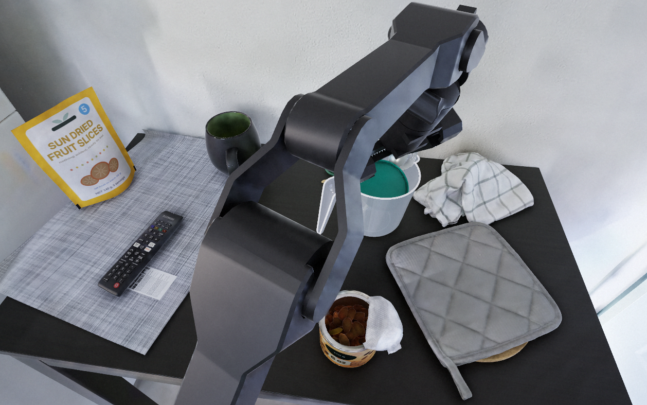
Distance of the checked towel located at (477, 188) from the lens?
Its depth is about 660 millimetres.
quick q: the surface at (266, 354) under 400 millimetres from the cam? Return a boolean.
True
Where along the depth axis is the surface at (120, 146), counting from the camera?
Its depth is about 698 millimetres.
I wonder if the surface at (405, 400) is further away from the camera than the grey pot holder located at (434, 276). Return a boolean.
False
